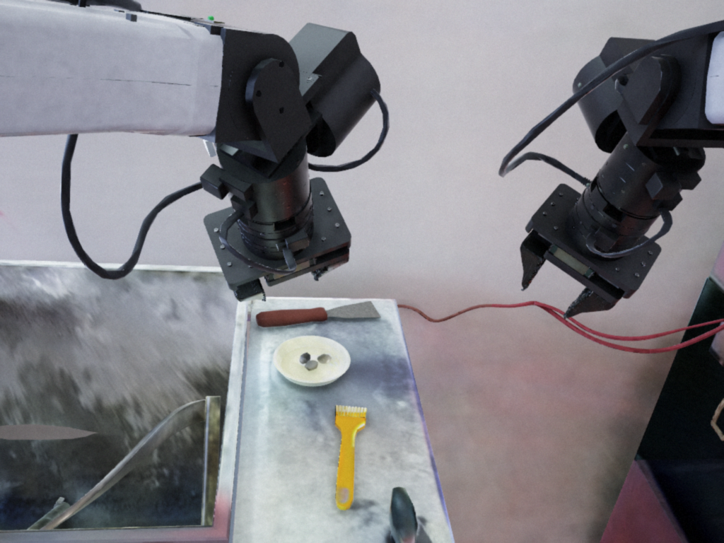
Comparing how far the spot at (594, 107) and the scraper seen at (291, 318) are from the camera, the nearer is the spot at (594, 107).
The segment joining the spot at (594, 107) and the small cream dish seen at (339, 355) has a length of 376 mm.
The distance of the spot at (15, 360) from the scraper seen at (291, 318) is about 345 mm.
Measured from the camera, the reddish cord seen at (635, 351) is 803 mm away.
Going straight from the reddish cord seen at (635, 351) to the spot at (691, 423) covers 305 mm.
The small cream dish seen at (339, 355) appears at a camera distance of 730 mm.
